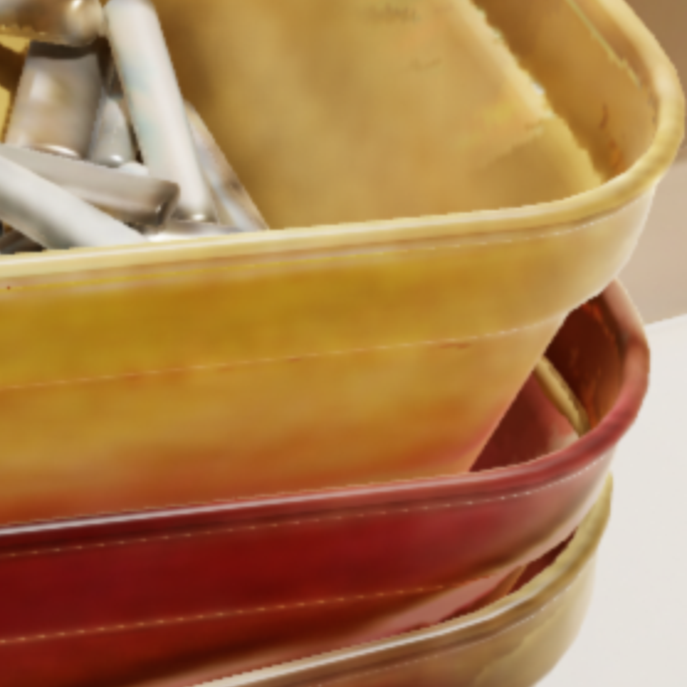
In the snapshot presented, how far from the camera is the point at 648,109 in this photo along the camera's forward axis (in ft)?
1.264

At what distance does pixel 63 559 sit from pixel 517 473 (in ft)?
0.168

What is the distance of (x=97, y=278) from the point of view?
0.340 m

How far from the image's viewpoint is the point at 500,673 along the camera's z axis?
1.283 feet

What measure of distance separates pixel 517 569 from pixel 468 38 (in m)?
0.065

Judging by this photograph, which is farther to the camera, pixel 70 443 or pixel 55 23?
pixel 55 23

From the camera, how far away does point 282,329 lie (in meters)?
0.355

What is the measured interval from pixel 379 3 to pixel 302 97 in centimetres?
2.0

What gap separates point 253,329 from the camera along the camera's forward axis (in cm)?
35.4

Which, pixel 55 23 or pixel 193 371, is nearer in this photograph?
pixel 193 371

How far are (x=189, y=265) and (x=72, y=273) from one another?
0.48 inches

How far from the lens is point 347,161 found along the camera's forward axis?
44.1 centimetres

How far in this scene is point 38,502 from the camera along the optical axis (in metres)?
0.367

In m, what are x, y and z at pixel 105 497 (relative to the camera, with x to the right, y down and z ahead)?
(-0.025, 0.016, 0.371)

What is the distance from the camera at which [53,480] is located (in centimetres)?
36.5

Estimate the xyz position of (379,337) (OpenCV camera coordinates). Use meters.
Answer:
(0.004, -0.001, 0.361)

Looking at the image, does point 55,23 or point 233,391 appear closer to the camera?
point 233,391

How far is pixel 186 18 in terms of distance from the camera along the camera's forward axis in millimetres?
479

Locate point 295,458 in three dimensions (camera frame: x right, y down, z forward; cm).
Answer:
(-0.5, 1.2, 37.7)

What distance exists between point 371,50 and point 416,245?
8.8 centimetres

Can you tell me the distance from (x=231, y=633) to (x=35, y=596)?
0.029 meters
